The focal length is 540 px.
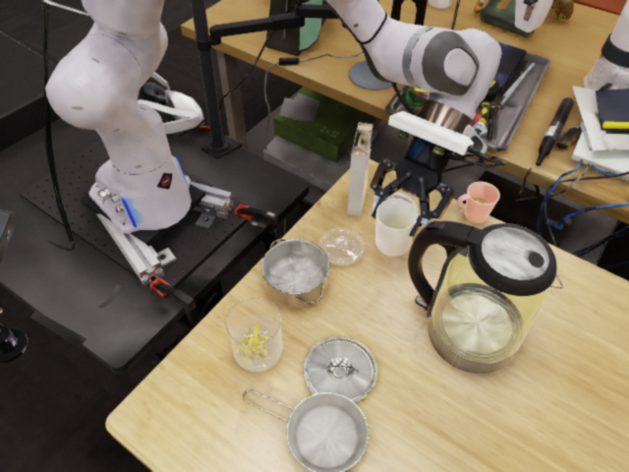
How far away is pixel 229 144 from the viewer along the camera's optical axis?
1351mm

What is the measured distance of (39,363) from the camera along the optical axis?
170.7 centimetres

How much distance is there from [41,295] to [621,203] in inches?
50.00

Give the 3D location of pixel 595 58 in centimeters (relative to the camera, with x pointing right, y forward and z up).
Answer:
(84.2, 162.3, 53.2)

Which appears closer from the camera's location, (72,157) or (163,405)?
(163,405)

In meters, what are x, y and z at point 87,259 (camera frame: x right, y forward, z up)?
(-0.469, 1.120, -0.048)

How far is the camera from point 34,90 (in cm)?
134.2

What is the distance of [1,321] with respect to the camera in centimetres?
180.4

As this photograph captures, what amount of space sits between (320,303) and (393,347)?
0.151 meters

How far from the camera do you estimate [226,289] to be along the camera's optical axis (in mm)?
1886

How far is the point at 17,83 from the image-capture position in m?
1.362

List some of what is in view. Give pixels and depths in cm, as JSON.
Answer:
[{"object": "white mug", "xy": [388, 242], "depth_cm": 95.4}, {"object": "steel lid", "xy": [325, 361], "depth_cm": 89.4}, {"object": "electric kettle", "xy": [517, 275], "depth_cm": 73.0}, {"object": "narrow box", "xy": [355, 198], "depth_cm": 107.1}, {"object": "silver metal container", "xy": [285, 265], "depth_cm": 102.6}]

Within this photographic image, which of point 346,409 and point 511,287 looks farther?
point 346,409

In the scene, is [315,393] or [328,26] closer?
[315,393]

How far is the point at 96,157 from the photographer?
4.256ft

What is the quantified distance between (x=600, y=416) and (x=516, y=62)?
1.049m

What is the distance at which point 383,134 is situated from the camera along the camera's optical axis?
91.85 inches

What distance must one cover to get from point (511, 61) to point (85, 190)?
1.192m
